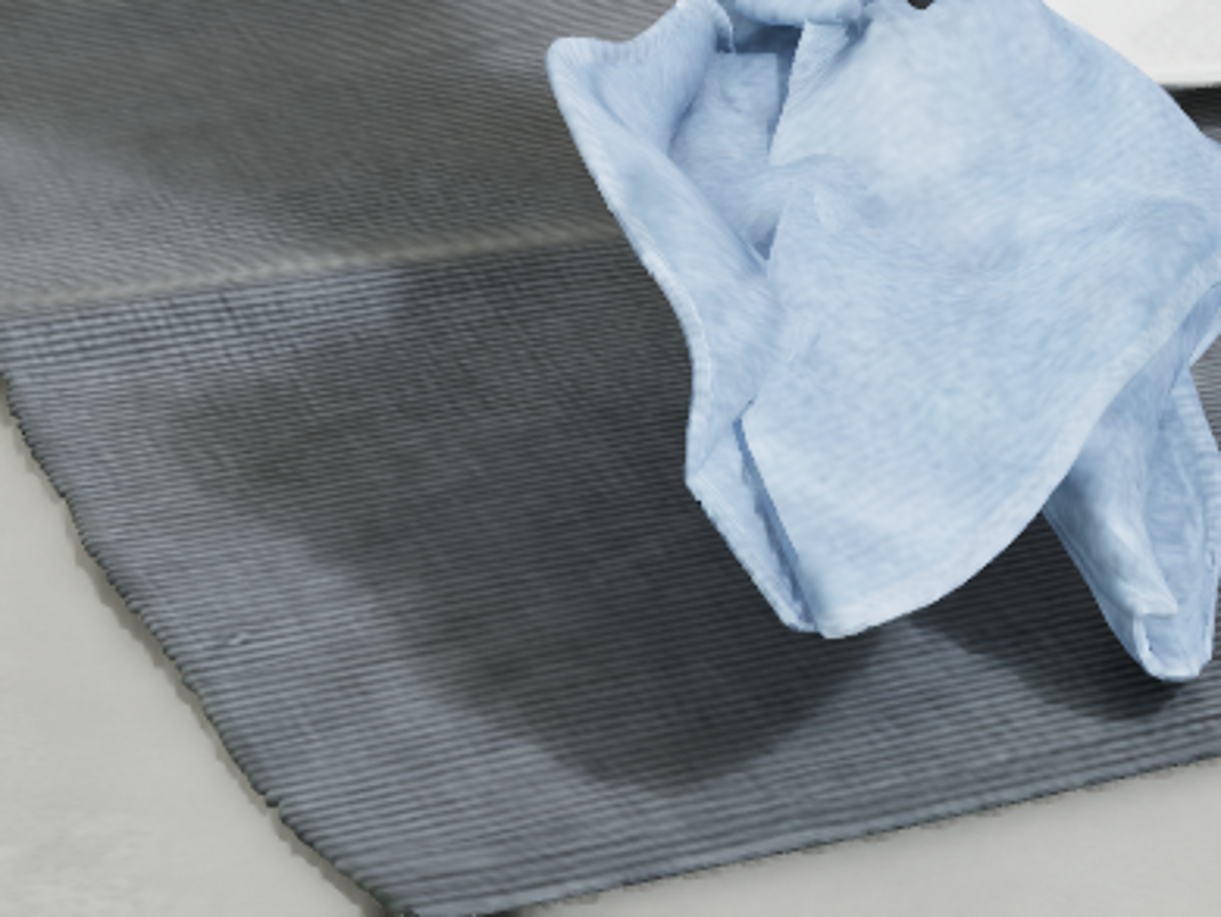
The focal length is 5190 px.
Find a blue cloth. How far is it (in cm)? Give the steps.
Location: (896, 292)
Opposite edges: (585, 37), (1220, 557)
Size in the image = sqrt((1220 - 585)**2 + (557 - 37)**2) = 821 px
True size ~ 12.4 cm
Distance from the camera = focal length * true size / size in the image = 5190 * 12.4 / 821 = 78.4 cm
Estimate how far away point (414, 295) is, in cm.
89.3
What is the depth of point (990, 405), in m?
0.748
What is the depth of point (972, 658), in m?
0.764
